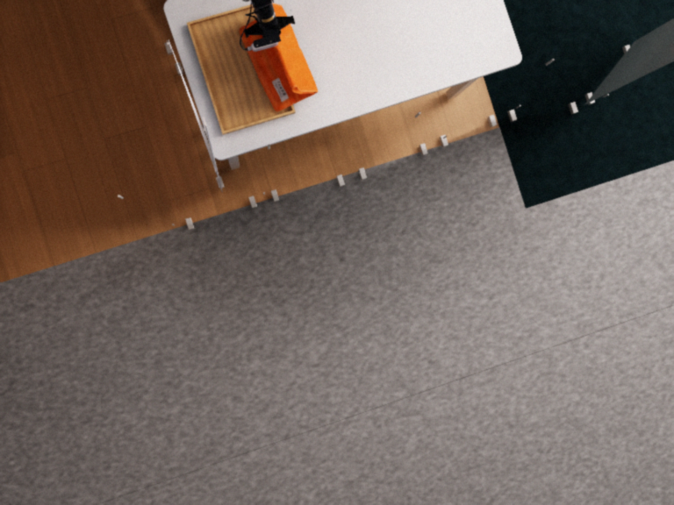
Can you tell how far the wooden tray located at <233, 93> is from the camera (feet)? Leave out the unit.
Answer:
9.0
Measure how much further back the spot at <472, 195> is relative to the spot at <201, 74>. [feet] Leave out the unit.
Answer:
2.8
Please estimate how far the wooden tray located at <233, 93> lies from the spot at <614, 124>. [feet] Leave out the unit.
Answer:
6.3
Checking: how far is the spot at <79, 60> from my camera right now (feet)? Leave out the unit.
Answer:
11.3
